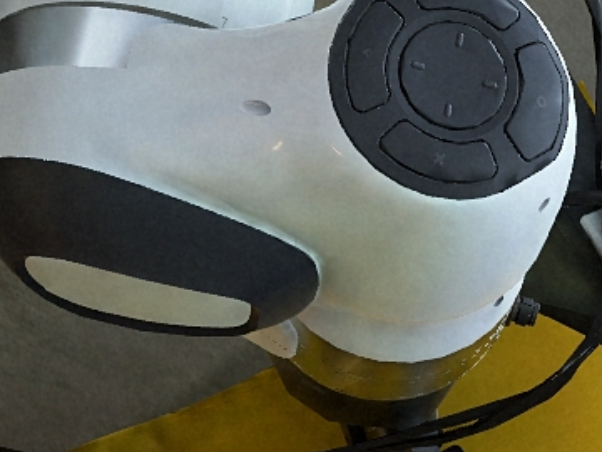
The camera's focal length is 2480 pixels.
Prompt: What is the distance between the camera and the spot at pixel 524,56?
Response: around 0.690 meters

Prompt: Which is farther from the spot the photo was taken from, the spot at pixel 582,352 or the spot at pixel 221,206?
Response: the spot at pixel 582,352

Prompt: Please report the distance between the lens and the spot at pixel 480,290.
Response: around 0.730 meters

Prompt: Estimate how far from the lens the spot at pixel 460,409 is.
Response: around 0.956 meters

